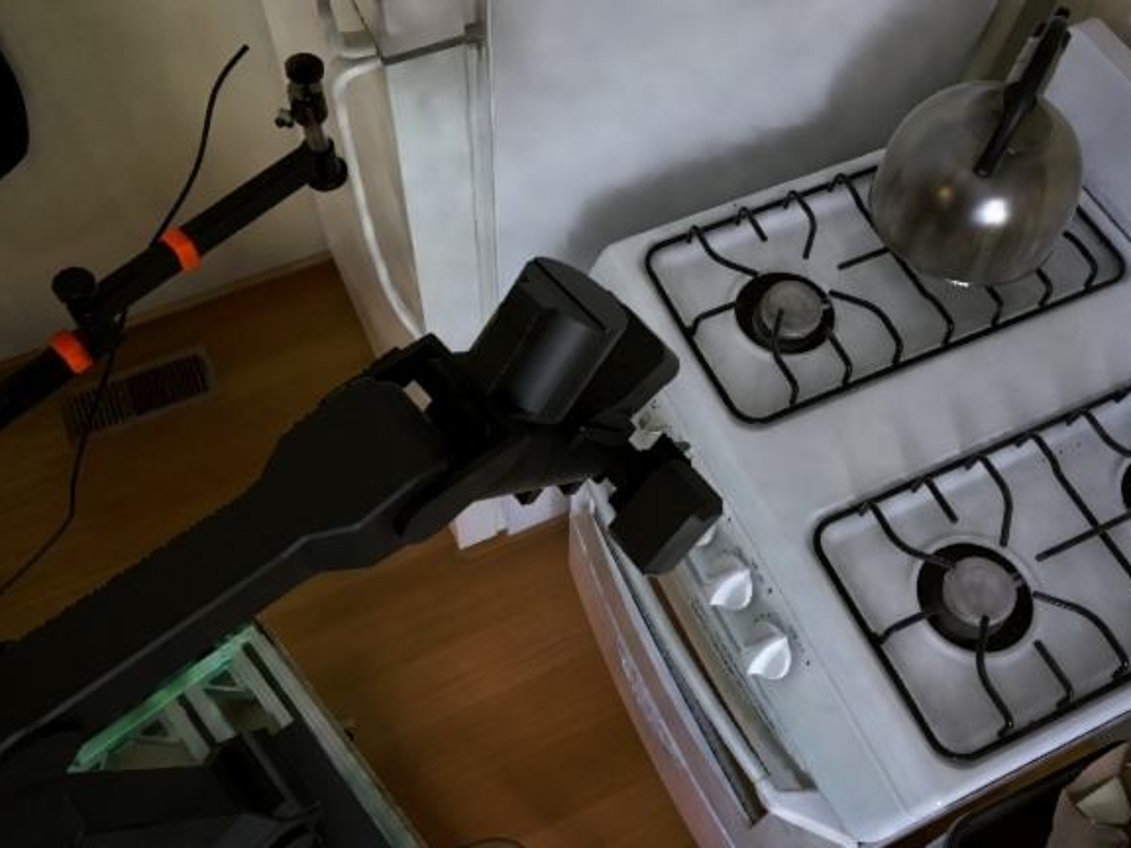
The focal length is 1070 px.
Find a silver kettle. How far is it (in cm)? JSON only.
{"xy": [917, 189], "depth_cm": 99.4}
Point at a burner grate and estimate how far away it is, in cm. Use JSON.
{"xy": [1031, 434], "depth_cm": 96.7}
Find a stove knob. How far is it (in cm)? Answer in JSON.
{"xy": [721, 585], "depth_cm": 96.0}
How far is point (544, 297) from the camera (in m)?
0.493
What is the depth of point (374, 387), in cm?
49.3
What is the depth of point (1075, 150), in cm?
98.0
